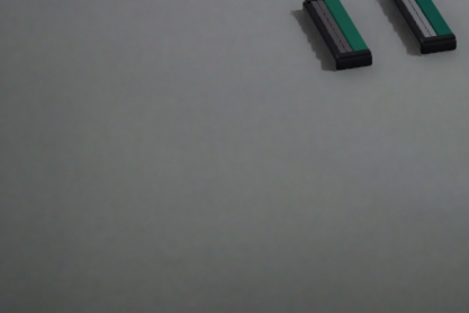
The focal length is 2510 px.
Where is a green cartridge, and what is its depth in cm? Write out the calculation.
Position in the image: (344, 32)
Opposite edges: (320, 41), (353, 23)
Span in the image = √((353 - 320)² + (41 - 23)²) = 38 px
Real span ≈ 1.1 cm
Depth = focal length × real span / span in the image = 2510 × 1.1 / 38 = 72.7 cm
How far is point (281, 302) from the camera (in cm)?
62.4
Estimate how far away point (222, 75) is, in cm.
72.2
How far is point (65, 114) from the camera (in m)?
0.703
